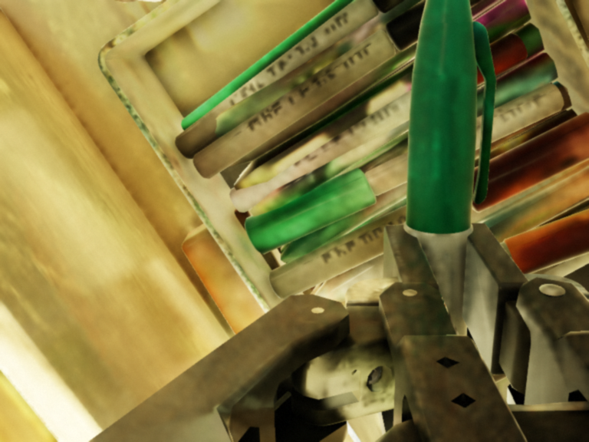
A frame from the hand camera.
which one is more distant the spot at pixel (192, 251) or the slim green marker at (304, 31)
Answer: spot at pixel (192, 251)
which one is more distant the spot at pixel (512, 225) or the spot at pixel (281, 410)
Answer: spot at pixel (512, 225)
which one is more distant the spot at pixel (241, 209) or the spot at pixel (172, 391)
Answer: spot at pixel (241, 209)
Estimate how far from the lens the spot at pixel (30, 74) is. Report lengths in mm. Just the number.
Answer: 270
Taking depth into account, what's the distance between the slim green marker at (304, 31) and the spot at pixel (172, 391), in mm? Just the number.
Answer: 182
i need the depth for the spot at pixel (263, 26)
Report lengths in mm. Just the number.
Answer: 279
